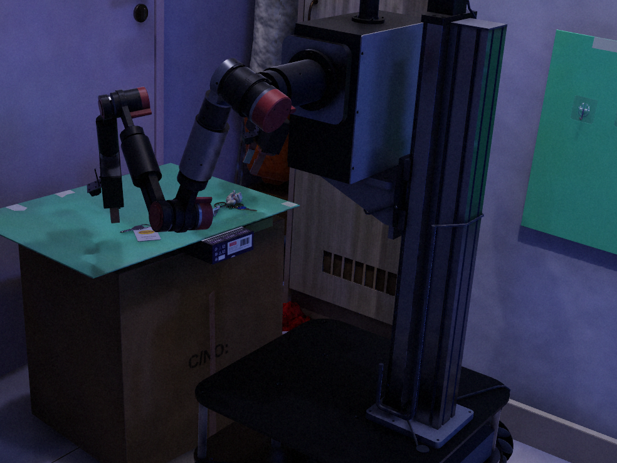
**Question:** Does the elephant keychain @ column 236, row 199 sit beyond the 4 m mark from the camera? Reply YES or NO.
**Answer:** NO

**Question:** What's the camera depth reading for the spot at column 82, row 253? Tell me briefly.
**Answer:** Roughly 2.20 m from the viewpoint.

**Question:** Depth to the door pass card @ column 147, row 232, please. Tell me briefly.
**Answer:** 2.32 m.

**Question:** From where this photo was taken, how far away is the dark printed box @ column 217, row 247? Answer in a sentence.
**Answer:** I'd estimate 2.29 m.

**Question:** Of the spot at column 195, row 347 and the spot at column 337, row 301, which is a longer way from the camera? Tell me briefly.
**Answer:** Looks like the spot at column 337, row 301.

